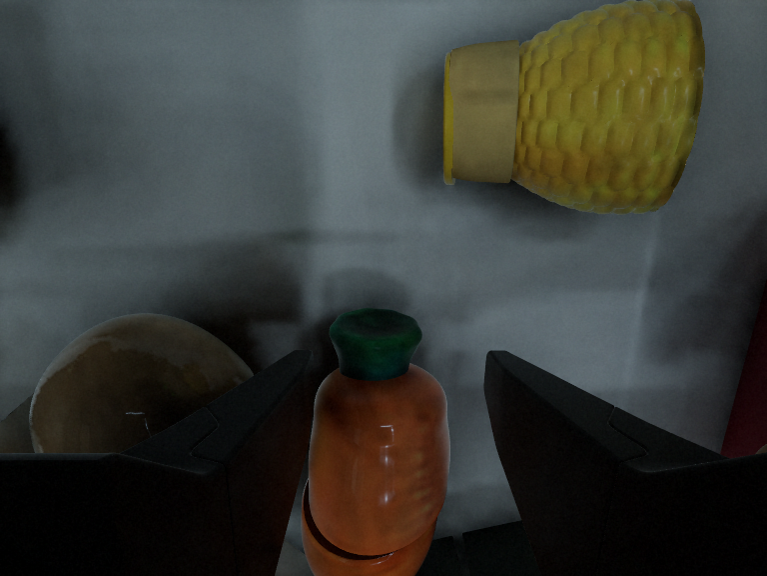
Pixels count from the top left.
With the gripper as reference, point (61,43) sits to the left.
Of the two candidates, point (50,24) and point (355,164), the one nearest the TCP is point (355,164).
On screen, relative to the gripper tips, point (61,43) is higher.
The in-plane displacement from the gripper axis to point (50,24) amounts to 7.2cm left and 7.3cm up.
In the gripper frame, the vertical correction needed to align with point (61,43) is 6.9cm up.
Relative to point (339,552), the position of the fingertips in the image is higher.
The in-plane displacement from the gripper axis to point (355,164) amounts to 1.0cm left and 4.4cm up.
